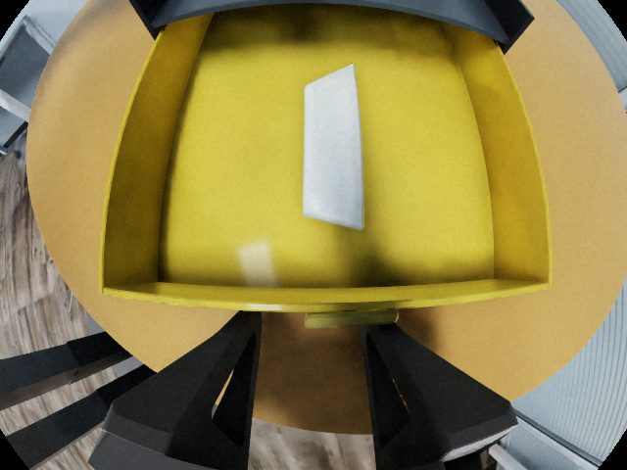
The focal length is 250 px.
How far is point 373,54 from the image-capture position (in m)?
0.134

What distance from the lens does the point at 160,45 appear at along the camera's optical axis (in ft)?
0.301

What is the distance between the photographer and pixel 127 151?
0.291 feet

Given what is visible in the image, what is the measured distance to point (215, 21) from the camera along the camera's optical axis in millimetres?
139

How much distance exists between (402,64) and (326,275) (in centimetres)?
14.3

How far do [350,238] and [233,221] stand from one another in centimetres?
5.8

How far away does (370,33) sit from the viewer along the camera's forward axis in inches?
5.39

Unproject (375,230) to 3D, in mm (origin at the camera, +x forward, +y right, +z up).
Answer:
(122, 31, 2)

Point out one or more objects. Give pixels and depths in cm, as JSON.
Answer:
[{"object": "white slanted slab", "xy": [341, 143], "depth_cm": 12.1}]

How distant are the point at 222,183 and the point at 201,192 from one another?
0.013 m

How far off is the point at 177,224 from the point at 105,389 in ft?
1.306

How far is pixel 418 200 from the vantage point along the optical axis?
0.124 meters

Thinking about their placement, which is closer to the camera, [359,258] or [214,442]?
[214,442]

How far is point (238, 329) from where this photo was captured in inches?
3.04

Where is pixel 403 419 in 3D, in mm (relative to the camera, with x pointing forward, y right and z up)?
(74, 34, -70)

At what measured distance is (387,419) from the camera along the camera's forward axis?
0.075 meters

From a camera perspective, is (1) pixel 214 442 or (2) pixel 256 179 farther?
(2) pixel 256 179
